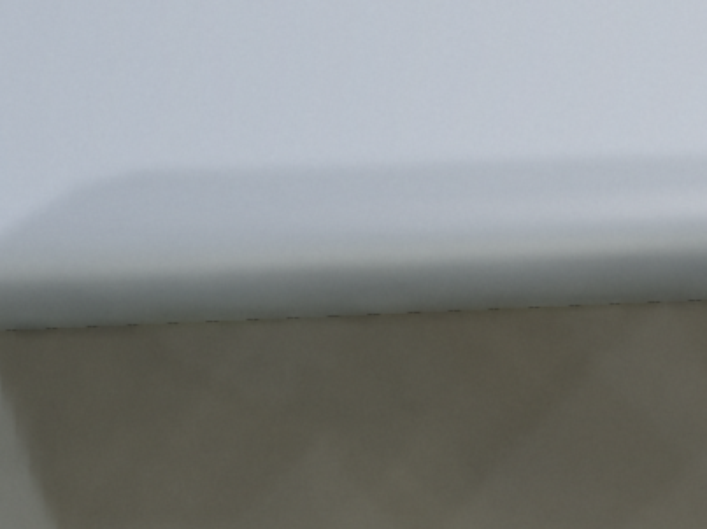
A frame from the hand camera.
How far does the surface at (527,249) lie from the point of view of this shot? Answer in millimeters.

The camera is 43 mm from the surface at (527,249).

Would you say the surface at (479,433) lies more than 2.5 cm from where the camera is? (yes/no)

Yes.

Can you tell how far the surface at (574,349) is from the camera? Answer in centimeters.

The surface at (574,349) sits about 4.4 cm away.

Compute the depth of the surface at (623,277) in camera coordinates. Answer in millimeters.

Estimated at 42 mm.

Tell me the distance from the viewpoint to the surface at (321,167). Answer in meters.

Roughly 0.045 m from the viewpoint.

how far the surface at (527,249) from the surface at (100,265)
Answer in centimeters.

roughly 1.0 cm

